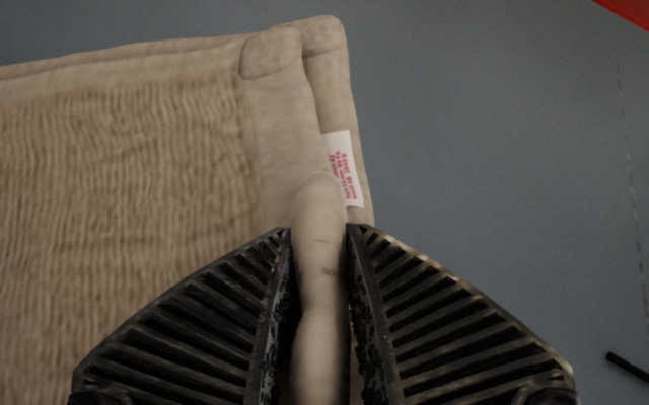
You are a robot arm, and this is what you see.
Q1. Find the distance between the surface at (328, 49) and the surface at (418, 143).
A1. They're about 1533 millimeters apart.

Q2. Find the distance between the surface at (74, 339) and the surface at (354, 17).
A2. Looks like 1692 millimeters.

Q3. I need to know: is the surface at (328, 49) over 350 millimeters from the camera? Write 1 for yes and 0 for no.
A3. 0

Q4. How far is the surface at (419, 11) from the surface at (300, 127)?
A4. The distance is about 1799 millimeters.

